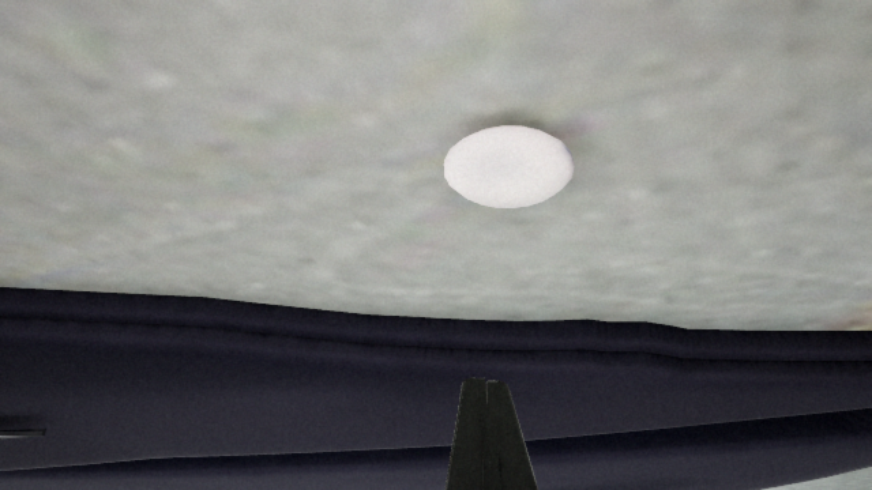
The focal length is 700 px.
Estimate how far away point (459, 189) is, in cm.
11.6
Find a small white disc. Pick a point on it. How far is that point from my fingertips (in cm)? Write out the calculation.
Where the fingertips would meet: pixel (484, 429), depth ~ 11.6 cm
Small white disc: pixel (538, 165), depth ~ 10.9 cm
Ahead = object depth - fingertip depth = 10.9 - 11.6 = -0.7 cm
Right of the fingertips ~ 0.8 cm
Down from the fingertips ~ -4.3 cm
Total distance = sqrt(ahead**2 + right**2 + down**2) = sqrt((-0.7)**2 + 0.8**2 + (-4.3)**2) = 4.4 cm
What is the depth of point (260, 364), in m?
0.174
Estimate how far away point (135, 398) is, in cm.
20.7
